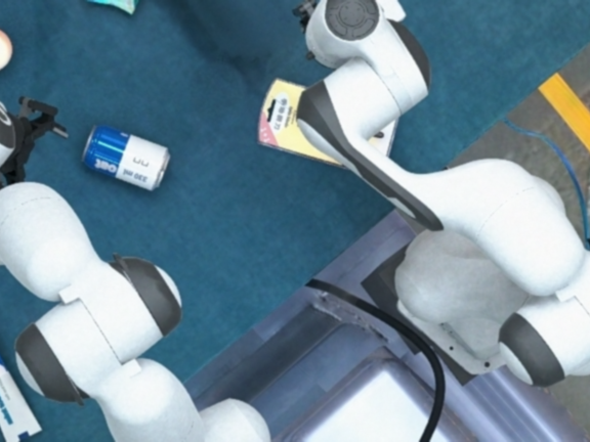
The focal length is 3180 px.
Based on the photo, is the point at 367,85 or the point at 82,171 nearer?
the point at 367,85

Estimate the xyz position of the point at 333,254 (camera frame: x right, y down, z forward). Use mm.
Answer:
(55, 48, 4595)

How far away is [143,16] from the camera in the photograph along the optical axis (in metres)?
4.612

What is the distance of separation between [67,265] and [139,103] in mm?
715

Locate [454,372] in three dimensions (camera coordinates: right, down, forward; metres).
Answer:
(0.229, 0.219, 4.582)

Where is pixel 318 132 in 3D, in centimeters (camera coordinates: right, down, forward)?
(2.9, -11.2, 401.4)

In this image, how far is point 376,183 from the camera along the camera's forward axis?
13.086ft

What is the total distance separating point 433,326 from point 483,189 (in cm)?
69.2

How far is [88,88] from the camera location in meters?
4.594

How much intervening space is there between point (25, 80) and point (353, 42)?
76.0 cm

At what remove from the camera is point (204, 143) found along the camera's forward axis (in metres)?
4.598

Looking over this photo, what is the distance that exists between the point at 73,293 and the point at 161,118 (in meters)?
0.708

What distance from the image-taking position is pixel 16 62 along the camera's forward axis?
459.1cm

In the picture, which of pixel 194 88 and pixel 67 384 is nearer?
pixel 67 384

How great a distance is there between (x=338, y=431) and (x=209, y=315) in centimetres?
25.0

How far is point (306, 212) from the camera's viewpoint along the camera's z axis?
4599 mm

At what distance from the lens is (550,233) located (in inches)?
152.98

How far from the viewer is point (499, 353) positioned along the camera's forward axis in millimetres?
4586

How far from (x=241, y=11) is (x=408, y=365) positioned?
2.189 feet

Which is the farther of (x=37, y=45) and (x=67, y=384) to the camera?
(x=37, y=45)

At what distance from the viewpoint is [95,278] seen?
3.942 meters
